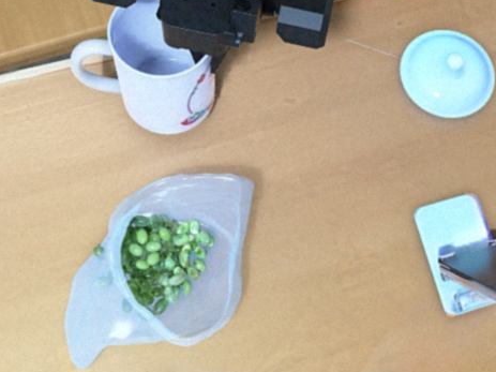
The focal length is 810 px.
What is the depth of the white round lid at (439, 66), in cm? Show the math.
Real span ≈ 10.0 cm
Opposite edges: (413, 40), (480, 107)
Span in the image = √((480 - 413)² + (107 - 40)²) = 95 px
Distance = focal length × real span / span in the image = 810 × 10.0 / 95 = 85.3 cm
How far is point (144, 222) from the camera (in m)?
0.737
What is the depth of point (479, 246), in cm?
77.8
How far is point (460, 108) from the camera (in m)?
0.825
